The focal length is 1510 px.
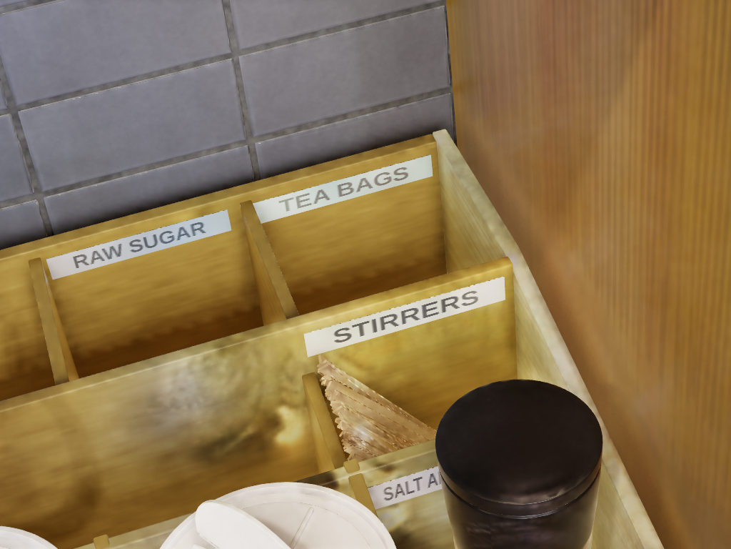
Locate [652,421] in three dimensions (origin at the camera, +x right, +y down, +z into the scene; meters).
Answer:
(0.104, 0.053, 0.547)

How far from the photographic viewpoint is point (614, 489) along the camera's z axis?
569 millimetres

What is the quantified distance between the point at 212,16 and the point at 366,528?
26.8 cm

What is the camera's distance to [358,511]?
46.8 centimetres

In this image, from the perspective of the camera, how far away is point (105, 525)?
645mm

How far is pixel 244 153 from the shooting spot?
693 millimetres

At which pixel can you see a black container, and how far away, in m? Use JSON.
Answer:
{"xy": [523, 490], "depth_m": 0.508}

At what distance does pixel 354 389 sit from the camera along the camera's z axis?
622 mm

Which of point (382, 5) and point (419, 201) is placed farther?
point (419, 201)

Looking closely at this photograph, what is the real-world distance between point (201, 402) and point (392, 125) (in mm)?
172

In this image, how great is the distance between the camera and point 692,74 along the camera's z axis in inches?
16.77

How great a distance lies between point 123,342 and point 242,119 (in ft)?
0.40

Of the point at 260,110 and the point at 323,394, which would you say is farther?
the point at 260,110

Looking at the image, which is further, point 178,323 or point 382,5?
point 178,323

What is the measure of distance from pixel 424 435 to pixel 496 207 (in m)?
0.11

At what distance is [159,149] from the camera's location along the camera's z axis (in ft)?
2.23

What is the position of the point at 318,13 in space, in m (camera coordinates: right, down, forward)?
(-0.020, -0.114, 0.658)

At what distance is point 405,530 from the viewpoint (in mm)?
607
